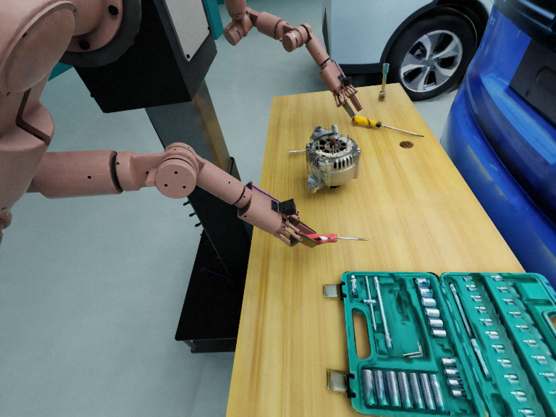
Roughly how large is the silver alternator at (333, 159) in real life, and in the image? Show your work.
Physical size ≈ 16.8 cm
Opposite edges: (332, 131), (335, 188)
Size in pixels = √((335 - 332)² + (188 - 131)²) = 57 px
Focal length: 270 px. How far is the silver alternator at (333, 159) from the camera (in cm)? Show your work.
Depth = focal length × physical size / size in pixels = 270 × 16.8 / 57 = 79.6 cm
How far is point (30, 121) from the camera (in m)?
0.24
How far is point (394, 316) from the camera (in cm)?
52.3
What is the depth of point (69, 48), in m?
0.34
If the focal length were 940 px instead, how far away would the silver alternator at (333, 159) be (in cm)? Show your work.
Depth = focal length × physical size / size in pixels = 940 × 16.8 / 57 = 277.1 cm
